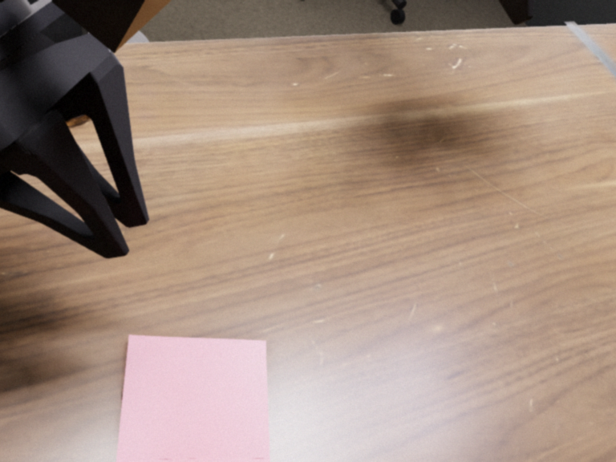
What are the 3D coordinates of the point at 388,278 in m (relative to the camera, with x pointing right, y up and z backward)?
(0.053, -0.032, -0.395)

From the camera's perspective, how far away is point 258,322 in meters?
0.35

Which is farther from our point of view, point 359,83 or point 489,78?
point 489,78

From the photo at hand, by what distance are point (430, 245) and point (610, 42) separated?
42.0 cm

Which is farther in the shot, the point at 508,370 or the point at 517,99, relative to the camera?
the point at 517,99

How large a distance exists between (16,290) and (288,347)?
0.510ft

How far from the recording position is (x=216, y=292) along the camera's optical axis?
35.7 cm

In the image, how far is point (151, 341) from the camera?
32.4cm

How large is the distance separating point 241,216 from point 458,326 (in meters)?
0.16

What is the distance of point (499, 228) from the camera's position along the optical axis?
449 millimetres

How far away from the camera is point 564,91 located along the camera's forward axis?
58.8cm

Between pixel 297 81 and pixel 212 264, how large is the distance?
202 mm

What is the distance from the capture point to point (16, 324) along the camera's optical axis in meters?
0.32

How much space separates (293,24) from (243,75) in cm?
172.0

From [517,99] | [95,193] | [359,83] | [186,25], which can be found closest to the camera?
[95,193]

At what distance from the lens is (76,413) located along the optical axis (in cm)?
29.6

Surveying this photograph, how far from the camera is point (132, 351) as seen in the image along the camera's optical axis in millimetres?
318

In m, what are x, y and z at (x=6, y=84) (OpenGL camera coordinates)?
(-0.103, 0.050, -0.203)

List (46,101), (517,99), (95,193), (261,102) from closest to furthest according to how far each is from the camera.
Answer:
(46,101) < (95,193) < (261,102) < (517,99)

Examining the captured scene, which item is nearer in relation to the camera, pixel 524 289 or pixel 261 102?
pixel 524 289

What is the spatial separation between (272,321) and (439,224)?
15.5cm

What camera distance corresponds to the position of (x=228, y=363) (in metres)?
0.33

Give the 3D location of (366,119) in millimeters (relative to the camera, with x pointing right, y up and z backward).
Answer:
(48, 91, -489)
